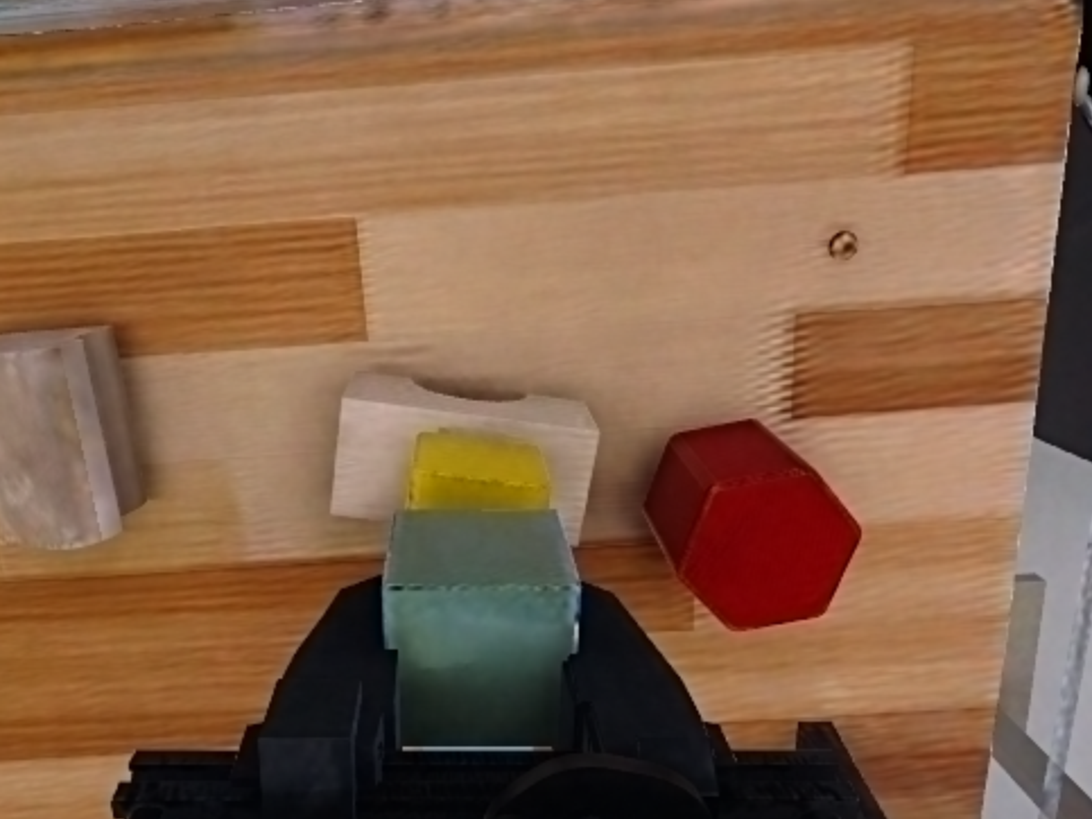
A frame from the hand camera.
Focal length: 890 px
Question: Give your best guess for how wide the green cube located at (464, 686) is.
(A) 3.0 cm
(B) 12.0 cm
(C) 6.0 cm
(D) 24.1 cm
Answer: (A)

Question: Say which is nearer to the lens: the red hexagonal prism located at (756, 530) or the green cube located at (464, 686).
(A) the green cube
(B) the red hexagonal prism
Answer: (A)

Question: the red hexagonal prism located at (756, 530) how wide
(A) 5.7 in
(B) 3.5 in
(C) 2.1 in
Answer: (C)

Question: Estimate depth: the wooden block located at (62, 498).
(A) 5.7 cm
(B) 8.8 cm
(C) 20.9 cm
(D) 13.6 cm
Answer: (C)

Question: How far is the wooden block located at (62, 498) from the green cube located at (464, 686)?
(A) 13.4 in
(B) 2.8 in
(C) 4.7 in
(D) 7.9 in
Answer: (C)

